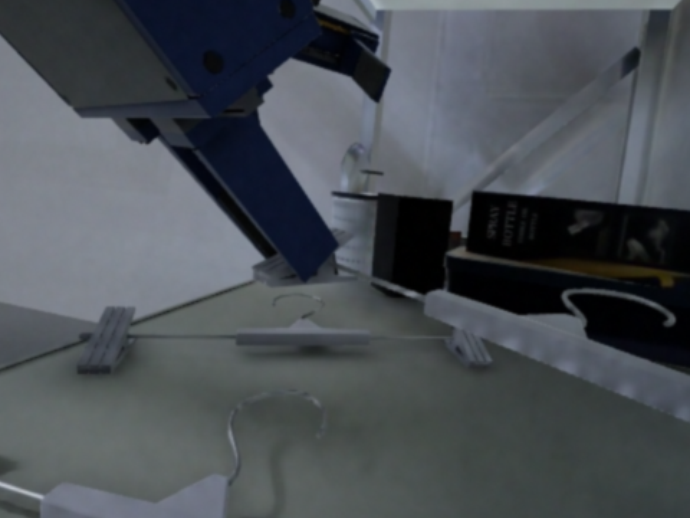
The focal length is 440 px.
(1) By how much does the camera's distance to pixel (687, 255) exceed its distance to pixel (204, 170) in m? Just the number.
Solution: 0.130
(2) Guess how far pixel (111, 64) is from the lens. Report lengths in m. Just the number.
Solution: 0.133
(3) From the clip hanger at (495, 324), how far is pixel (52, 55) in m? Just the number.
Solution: 0.190
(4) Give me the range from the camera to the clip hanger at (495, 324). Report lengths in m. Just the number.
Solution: 0.157
